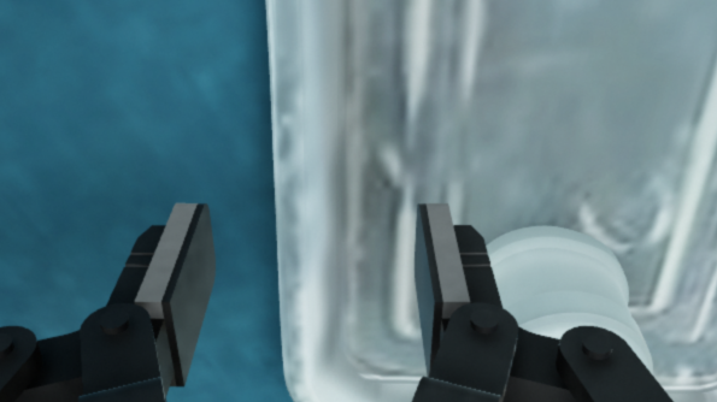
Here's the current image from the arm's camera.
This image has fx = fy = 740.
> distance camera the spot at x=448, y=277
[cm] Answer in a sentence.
I'd say 14.3 centimetres.
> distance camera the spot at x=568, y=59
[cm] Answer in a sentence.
I'd say 21.6 centimetres.
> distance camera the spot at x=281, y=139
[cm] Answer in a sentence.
I'd say 21.2 centimetres.
